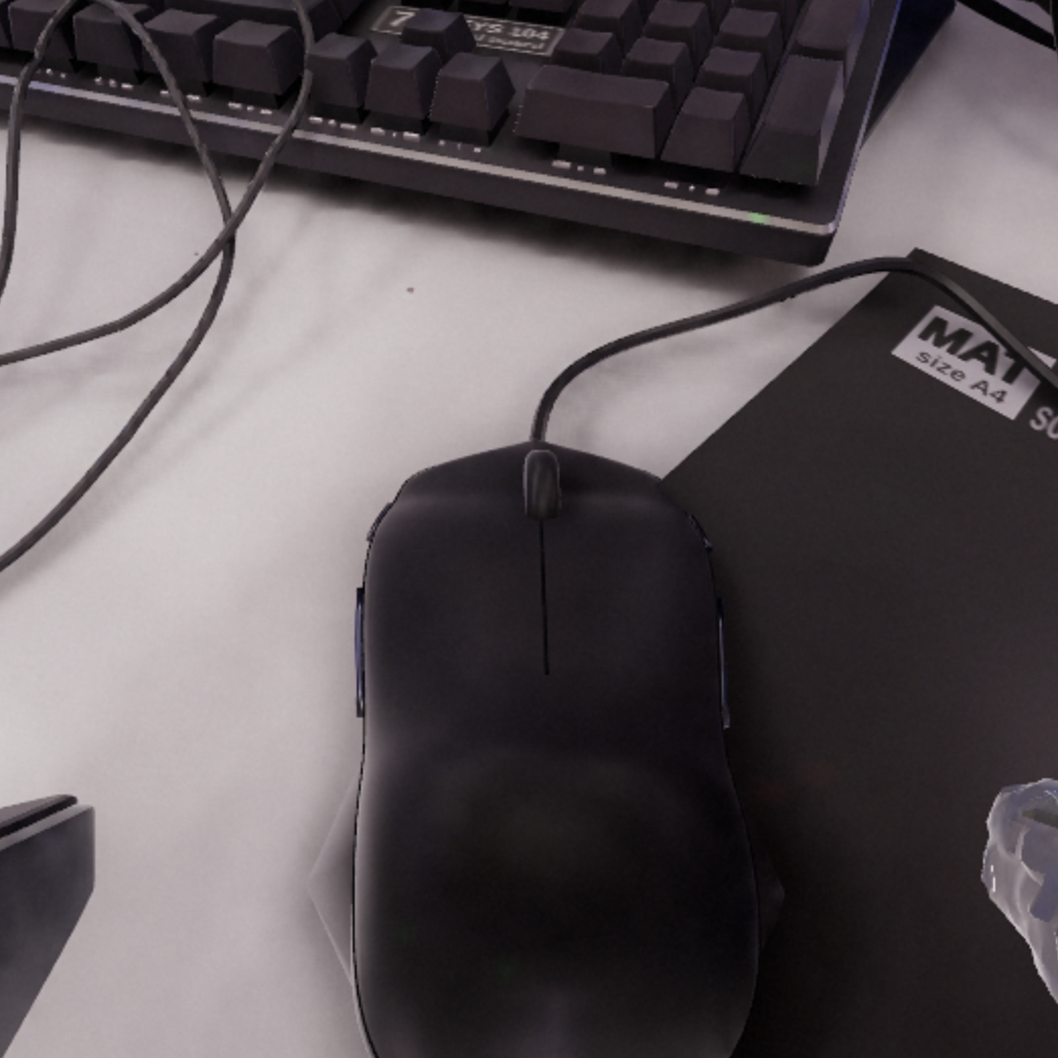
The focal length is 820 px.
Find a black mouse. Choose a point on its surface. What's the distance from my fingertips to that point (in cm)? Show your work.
Where the fingertips would meet: pixel (544, 882), depth ≈ 7.5 cm
Black mouse: pixel (540, 815), depth ≈ 9.7 cm
Ahead = object depth − fingertip depth = 9.7 − 7.5 = 2.2 cm
Right of the fingertips ≈ 0.1 cm
Down from the fingertips ≈ 0.1 cm
Distance = √(ahead² + right² + down²) = √(2.2² + 0.1² + 0.1²) = 2.2 cm
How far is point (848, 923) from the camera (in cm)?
12.5
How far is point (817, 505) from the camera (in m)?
0.164
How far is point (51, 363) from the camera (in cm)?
20.6
